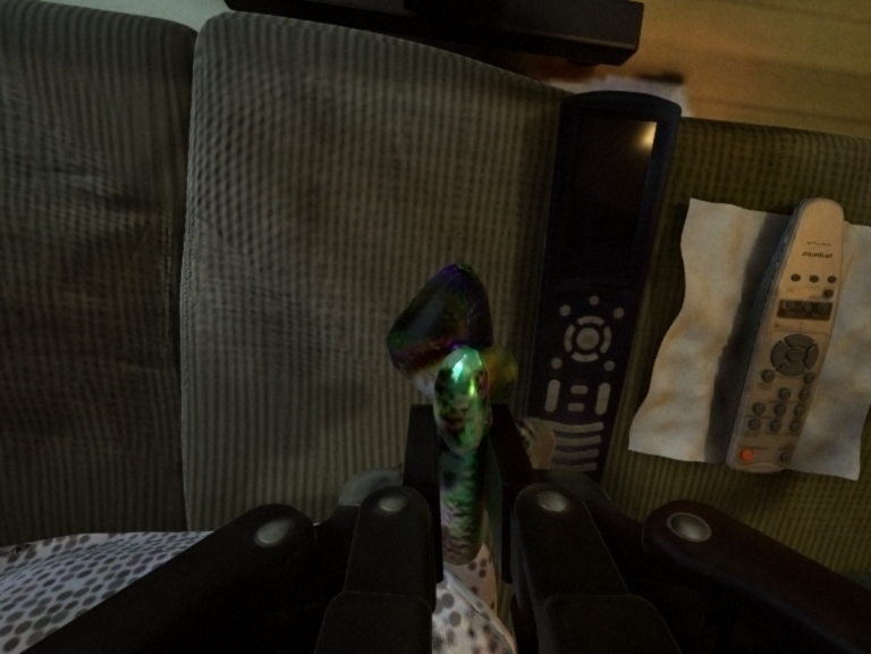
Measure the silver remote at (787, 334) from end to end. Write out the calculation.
Physical size ~ 16.9 cm
Endpoints: (748, 472), (826, 198)
Apparent size = sqrt((826 - 748)**2 + (472 - 198)**2) = 285 px
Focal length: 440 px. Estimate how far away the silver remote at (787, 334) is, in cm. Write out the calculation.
Depth = focal length * physical size / apparent size = 440 * 16.9 / 285 = 26.1 cm
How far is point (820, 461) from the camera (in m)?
0.303
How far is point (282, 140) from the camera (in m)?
0.236
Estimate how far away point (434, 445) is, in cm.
9.5
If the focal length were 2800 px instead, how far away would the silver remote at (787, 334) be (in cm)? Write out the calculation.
Depth = focal length * physical size / apparent size = 2800 * 16.9 / 285 = 166.0 cm
